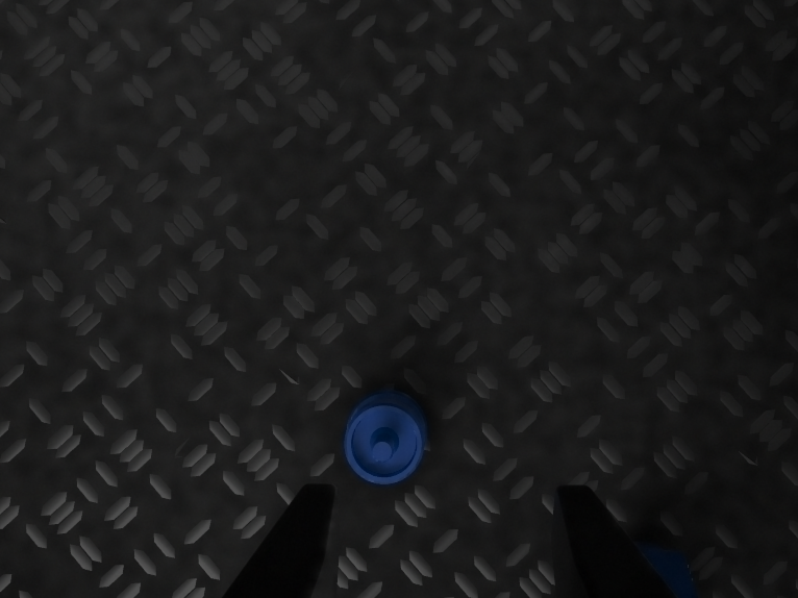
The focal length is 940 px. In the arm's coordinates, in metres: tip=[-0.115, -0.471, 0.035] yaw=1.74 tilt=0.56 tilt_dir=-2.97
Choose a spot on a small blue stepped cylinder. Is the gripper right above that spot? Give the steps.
Small blue stepped cylinder: pixel (395, 425)
Where the gripper would land: (438, 443)
Gap right in the picture ≈ -0.007 m
Gap up in the picture ≈ 0.005 m
Picture right, in the arm's axes = (cos(yaw), sin(yaw)) = (cos(1.74), sin(1.74)) = (-0.168, 0.986)
Picture up, in the arm's axes = (-sin(yaw), cos(yaw)) = (-0.986, -0.168)
Move = gap right × picture right + gap up × picture up = -0.007 × (-0.168, 0.986) + 0.005 × (-0.986, -0.168) = (-0.004, -0.008) m
New position = tip + move = (-0.115, -0.471) + (-0.004, -0.008) = (-0.119, -0.479) m
Length of the move = √((-0.004)² + (-0.008)²) = 0.009 m
Lined up (within 0.02 m)? 0.009 < 0.02, so yes
